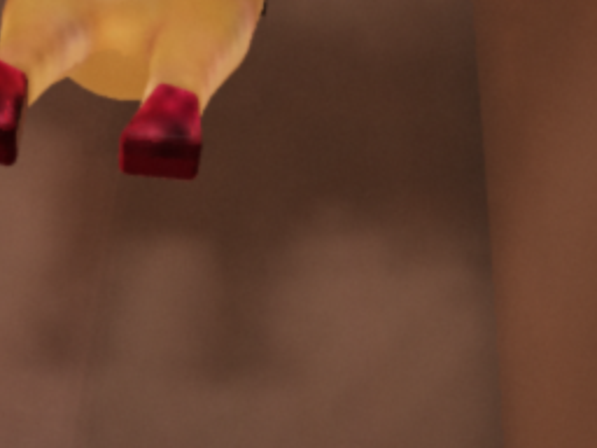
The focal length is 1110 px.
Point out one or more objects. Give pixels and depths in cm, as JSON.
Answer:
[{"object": "orange rubber chicken toy", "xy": [143, 26], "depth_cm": 19.6}]

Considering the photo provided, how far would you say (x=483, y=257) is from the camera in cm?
25.4

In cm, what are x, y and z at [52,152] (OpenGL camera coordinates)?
(-5.8, 1.7, -25.7)

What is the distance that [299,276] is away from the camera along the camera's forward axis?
0.802 ft

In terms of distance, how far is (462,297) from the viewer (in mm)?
247

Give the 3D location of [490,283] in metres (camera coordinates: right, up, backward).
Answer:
(0.042, -0.013, -0.250)

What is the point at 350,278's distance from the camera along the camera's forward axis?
0.807ft

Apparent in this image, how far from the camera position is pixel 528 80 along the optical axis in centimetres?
23.6

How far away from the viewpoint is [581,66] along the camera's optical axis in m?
0.198

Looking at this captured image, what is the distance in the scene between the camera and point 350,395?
228 mm

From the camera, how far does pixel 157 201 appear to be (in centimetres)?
25.2
